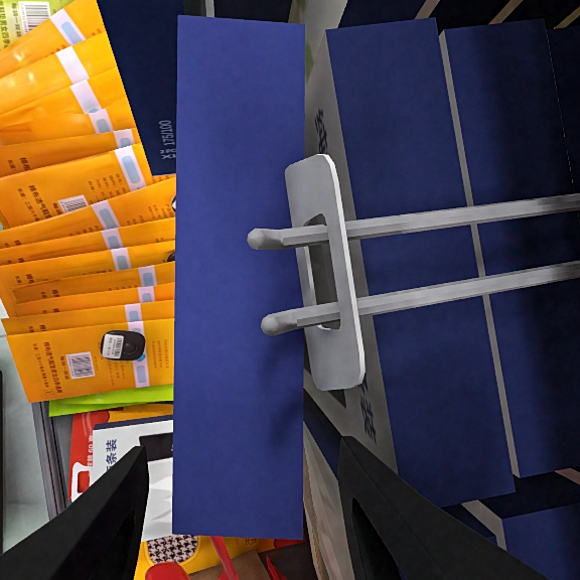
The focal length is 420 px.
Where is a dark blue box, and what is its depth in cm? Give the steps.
Pixel: (216, 93)
Opposite edges: (267, 538), (273, 22)
Size in pixels = sqrt((273 - 267)**2 + (538 - 22)**2) = 516 px
Actual size ~ 12.6 cm
Depth = focal length * actual size / size in pixels = 420 * 12.6 / 516 = 10.3 cm
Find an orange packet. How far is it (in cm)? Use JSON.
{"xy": [151, 291], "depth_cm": 46.1}
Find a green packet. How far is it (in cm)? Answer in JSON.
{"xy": [147, 391], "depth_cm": 52.8}
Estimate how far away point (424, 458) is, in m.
0.107
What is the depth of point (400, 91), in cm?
10.9
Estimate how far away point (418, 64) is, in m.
0.110
